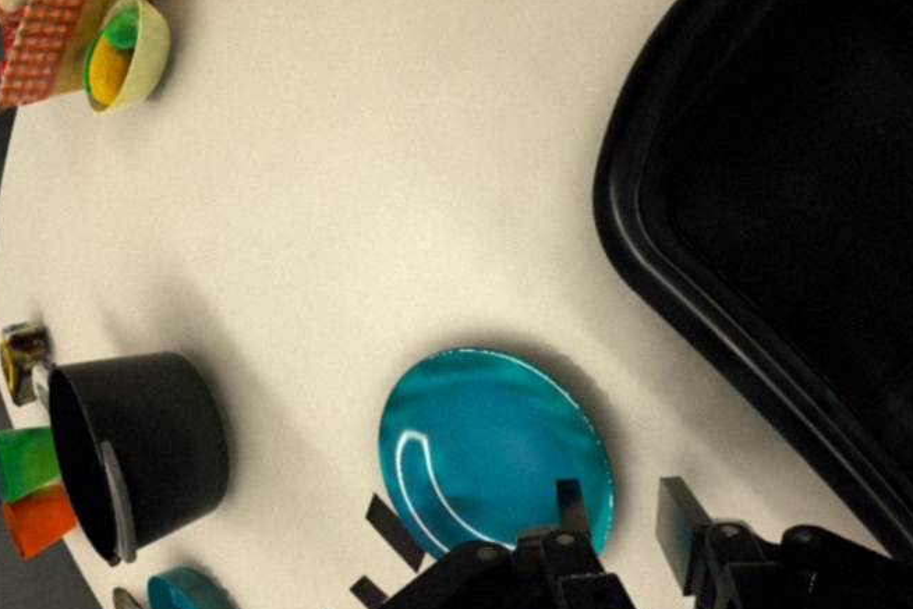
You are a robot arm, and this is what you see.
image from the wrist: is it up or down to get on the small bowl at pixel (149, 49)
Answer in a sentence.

To aim directly at the small bowl, the end effector must shift, in its own camera frame, up.

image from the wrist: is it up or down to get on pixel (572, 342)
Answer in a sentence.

To aim directly at pixel (572, 342), the end effector must shift, in its own camera frame, up.

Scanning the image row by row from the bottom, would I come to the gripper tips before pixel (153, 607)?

No.

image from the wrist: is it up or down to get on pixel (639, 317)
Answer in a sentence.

To aim directly at pixel (639, 317), the end effector must shift, in its own camera frame, up.

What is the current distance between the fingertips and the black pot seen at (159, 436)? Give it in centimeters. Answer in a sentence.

The black pot seen at (159, 436) is located 22.7 cm from the end effector's fingertips.

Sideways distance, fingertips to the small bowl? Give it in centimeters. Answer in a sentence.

Measured sideways from the fingers, the position of the small bowl is 25.3 cm to the left.

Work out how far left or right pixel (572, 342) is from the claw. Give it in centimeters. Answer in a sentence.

In the left-right direction, pixel (572, 342) is displaced from the claw by 1.2 cm to the left.

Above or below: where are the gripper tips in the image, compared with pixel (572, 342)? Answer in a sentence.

The gripper tips appear below pixel (572, 342) in the image.

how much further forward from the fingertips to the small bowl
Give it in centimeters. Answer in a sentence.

Looking down the gripper's axis, the fingertips are behind the small bowl by 11.3 cm.

